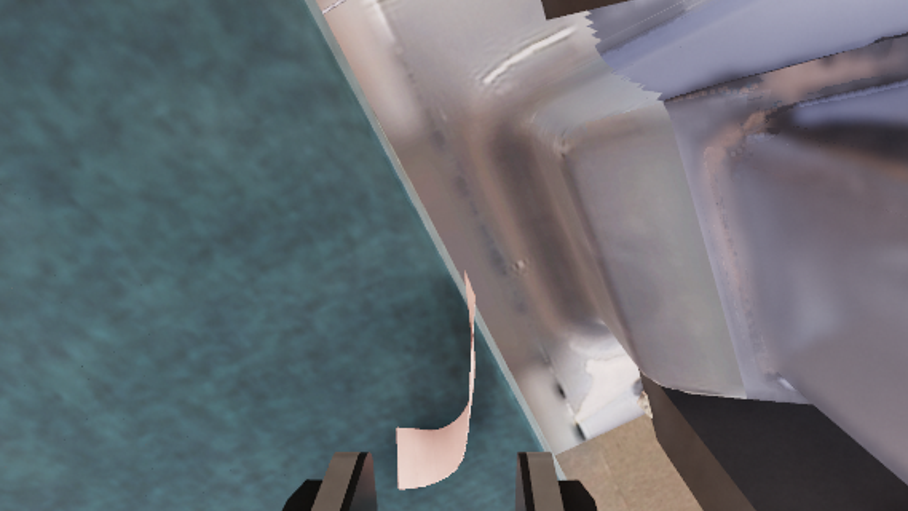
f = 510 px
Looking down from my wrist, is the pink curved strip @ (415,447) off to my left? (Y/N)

Y.

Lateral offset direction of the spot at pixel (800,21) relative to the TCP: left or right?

Confirmed: right.

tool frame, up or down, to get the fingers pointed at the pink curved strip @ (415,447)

Shift down.

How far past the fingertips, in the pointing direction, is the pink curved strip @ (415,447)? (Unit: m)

The pink curved strip @ (415,447): 0.05 metres.

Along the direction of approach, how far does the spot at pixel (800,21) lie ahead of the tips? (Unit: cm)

The spot at pixel (800,21) is 28 centimetres ahead.

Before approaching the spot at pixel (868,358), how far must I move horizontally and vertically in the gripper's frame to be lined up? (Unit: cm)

Move 20 centimetres to the right and 5 centimetres down.

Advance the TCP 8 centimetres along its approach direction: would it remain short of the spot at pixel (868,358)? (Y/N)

Y.

